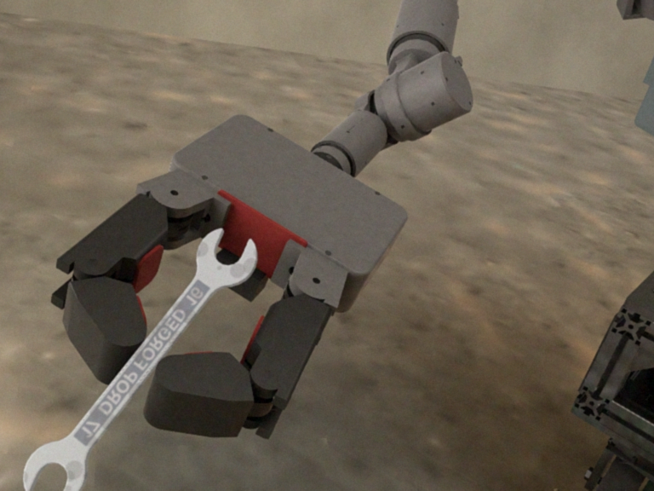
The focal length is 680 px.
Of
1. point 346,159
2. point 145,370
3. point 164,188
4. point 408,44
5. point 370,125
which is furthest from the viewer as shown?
point 408,44

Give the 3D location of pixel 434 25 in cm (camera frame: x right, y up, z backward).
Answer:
(11.9, 24.4, -75.0)

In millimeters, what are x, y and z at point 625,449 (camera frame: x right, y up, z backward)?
(421, -288, -957)

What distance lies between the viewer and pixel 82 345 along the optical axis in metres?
0.401

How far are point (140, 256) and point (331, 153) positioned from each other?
0.230 metres

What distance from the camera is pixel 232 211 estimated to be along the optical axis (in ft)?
1.658

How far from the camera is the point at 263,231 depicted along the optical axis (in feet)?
1.648

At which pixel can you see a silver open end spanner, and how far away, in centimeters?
[76, 465], 36.4 centimeters

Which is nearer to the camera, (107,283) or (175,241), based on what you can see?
(107,283)

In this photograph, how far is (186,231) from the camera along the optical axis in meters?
0.502

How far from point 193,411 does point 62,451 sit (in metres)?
0.072

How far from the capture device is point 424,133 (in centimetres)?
69.7

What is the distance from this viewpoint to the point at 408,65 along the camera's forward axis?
2.346ft

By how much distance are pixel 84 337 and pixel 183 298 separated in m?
0.064

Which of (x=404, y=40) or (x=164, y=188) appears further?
(x=404, y=40)

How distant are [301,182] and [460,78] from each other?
0.234 metres

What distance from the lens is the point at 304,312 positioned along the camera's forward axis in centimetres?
44.4

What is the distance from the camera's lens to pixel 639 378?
1000 mm
